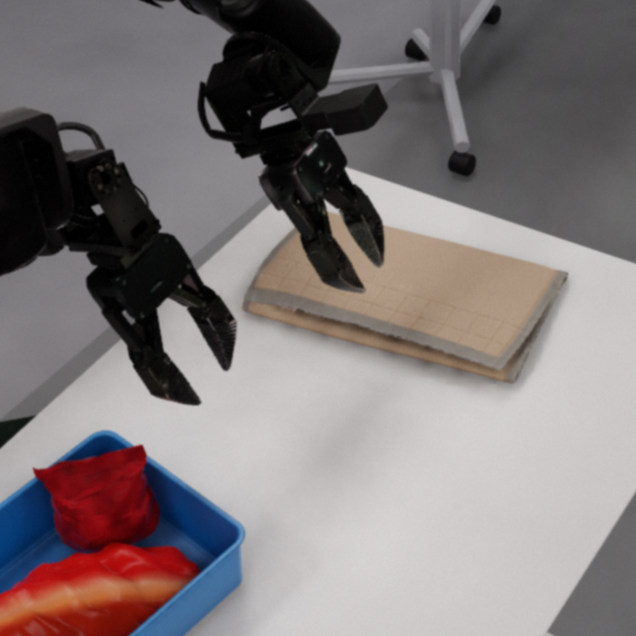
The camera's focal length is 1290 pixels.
Would you say the red bag at (85, 508) sits under 2 m away from the camera?
Answer: yep
Estimate the true distance between the spot at pixel (459, 551) and the red bag at (85, 508). (Unit: metres)
Answer: 0.36 m
How far apart are the spot at pixel (502, 134) and the spot at pixel (231, 140) in real space, point to point? (Unit: metres)
Answer: 1.95 m
Which of these two is further from the camera: the spot at pixel (459, 551), the spot at pixel (502, 134)?
Answer: the spot at pixel (502, 134)
is the camera less than 1 m away from the spot at pixel (345, 294)
Answer: nope
the depth at the spot at pixel (116, 401)? (Unit: metres)
Answer: 1.44 m
Tell me if the spot at pixel (231, 140) is beyond 2.7 m from the camera.
Answer: nope
What distance is the spot at pixel (419, 562) from the camera at? (Unit: metres)
Answer: 1.25 m
